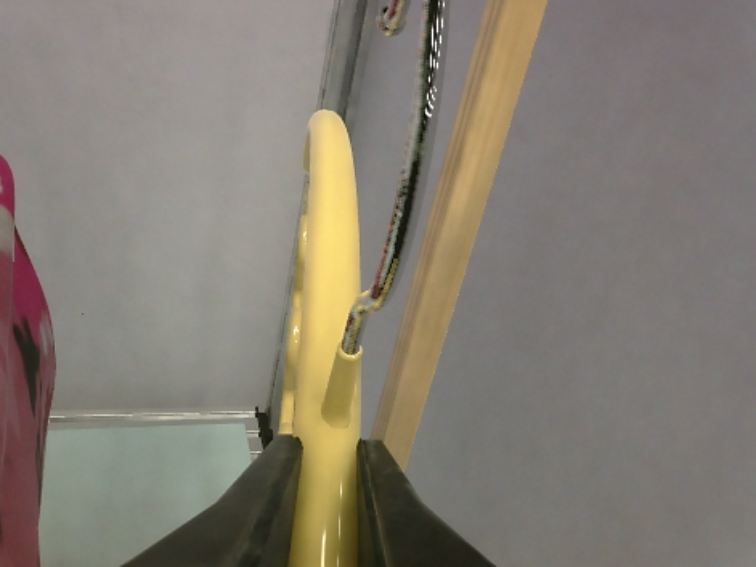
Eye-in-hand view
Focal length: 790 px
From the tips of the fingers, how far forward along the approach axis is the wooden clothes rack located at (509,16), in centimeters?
Close to 12.9 centimeters.

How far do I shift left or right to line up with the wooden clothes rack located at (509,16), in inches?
Maybe 1.8 inches right.

